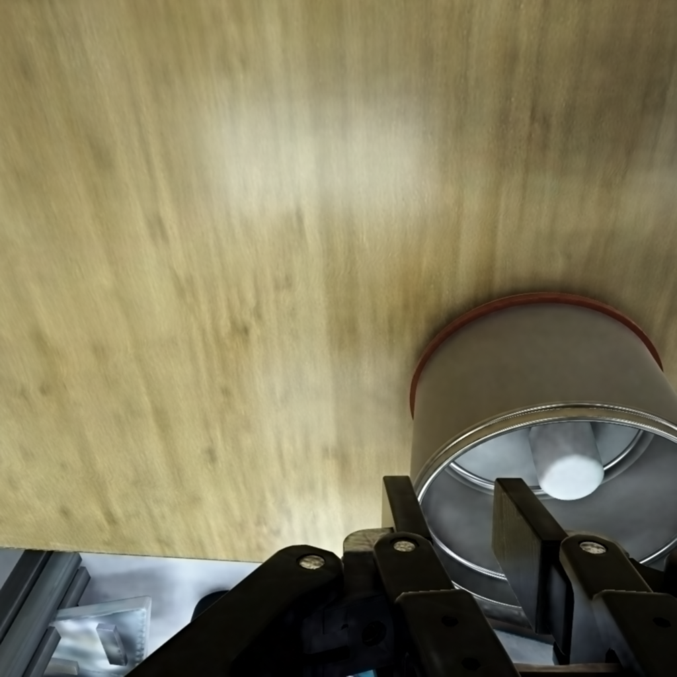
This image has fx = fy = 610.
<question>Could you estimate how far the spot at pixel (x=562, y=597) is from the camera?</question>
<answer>Depth: 11.9 centimeters.</answer>
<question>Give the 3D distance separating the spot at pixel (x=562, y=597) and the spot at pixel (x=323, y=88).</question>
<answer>19.0 centimeters</answer>
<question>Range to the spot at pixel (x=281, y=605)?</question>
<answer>9.9 centimeters from the camera.</answer>
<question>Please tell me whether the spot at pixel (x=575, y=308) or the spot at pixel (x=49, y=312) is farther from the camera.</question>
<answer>The more distant is the spot at pixel (x=49, y=312).</answer>
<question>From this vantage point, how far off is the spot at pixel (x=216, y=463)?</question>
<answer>I'd say 35.7 centimeters.</answer>
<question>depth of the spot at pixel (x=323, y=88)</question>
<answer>It's roughly 23.1 centimeters from the lens.</answer>
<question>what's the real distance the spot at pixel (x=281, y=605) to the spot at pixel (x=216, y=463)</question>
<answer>26.7 centimeters or so.</answer>
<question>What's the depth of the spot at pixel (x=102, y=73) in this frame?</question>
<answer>I'd say 23.6 centimeters.</answer>
